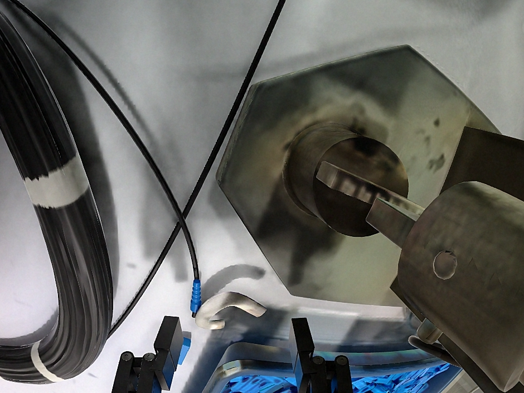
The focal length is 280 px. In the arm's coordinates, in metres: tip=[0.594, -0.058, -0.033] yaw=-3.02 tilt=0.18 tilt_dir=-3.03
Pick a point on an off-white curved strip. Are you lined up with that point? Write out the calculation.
Off-white curved strip: at (222, 298)
Spot straight below the gripper: (228, 306)
Offset right in the picture ~ -0.003 m
Offset up in the picture ~ 0.006 m
Picture right, in the arm's axes = (cos(yaw), sin(yaw)) = (cos(-3.02), sin(-3.02)) = (-0.993, -0.121)
Picture up, in the arm's axes = (-sin(yaw), cos(yaw)) = (0.121, -0.993)
Move = offset right * picture right + offset up * picture up = -0.003 * (-0.993, -0.121) + 0.006 * (0.121, -0.993) = (0.004, -0.006) m
Target = tip + move = (0.594, -0.058) + (0.004, -0.006) = (0.598, -0.064) m
Distance to move = sqrt(0.004**2 + (-0.006)**2) = 0.007 m
Lined up (within 0.02 m)? 0.007 < 0.02, so yes
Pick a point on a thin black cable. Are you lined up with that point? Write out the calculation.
Thin black cable: at (194, 259)
Spot straight below the gripper: (228, 306)
Offset right in the picture ~ -0.017 m
Offset up in the picture ~ 0.026 m
Picture right, in the arm's axes = (cos(yaw), sin(yaw)) = (cos(-3.02), sin(-3.02)) = (-0.993, -0.121)
Picture up, in the arm's axes = (-sin(yaw), cos(yaw)) = (0.121, -0.993)
Move = offset right * picture right + offset up * picture up = -0.017 * (-0.993, -0.121) + 0.026 * (0.121, -0.993) = (0.020, -0.024) m
Target = tip + move = (0.594, -0.058) + (0.020, -0.024) = (0.614, -0.082) m
Distance to move = sqrt(0.020**2 + (-0.024)**2) = 0.031 m
Lined up (within 0.02 m)? 0.031 >= 0.02, so no
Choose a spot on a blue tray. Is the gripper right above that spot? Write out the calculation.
Blue tray: at (272, 356)
Spot straight below the gripper: (228, 306)
Offset right in the picture ~ 0.026 m
Offset up in the picture ~ -0.051 m
Picture right, in the arm's axes = (cos(yaw), sin(yaw)) = (cos(-3.02), sin(-3.02)) = (-0.993, -0.121)
Picture up, in the arm's axes = (-sin(yaw), cos(yaw)) = (0.121, -0.993)
Move = offset right * picture right + offset up * picture up = 0.026 * (-0.993, -0.121) + (-0.051) * (0.121, -0.993) = (-0.032, 0.047) m
Target = tip + move = (0.594, -0.058) + (-0.032, 0.047) = (0.562, -0.011) m
Distance to move = sqrt((-0.032)**2 + 0.047**2) = 0.057 m
Lined up (within 0.02 m)? 0.057 >= 0.02, so no
